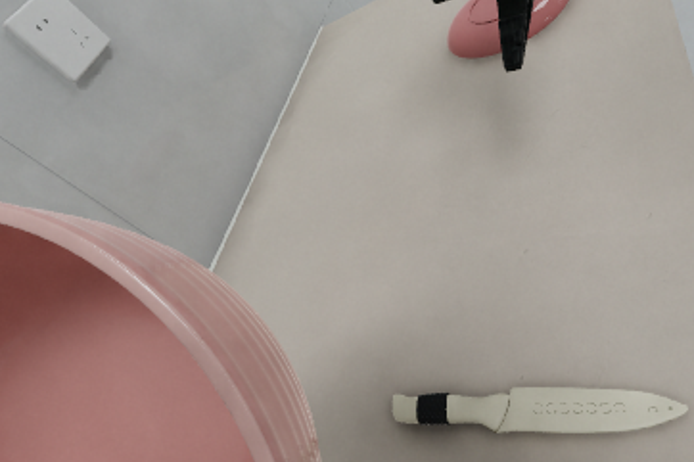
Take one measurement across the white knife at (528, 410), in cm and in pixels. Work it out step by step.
True span ≈ 19.5 cm
Opposite edges: (393, 410), (686, 410)
Span in pixels = 686 - 393 = 293 px
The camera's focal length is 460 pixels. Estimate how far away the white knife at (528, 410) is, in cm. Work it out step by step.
Distance from the camera = focal length * true span / span in pixels = 460 * 19.5 / 293 = 30.6 cm
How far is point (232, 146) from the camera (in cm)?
75.0
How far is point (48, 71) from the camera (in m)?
0.537
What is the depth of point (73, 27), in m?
0.559
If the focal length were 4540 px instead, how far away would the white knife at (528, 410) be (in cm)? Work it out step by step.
Distance from the camera = focal length * true span / span in pixels = 4540 * 19.5 / 293 = 302.2 cm
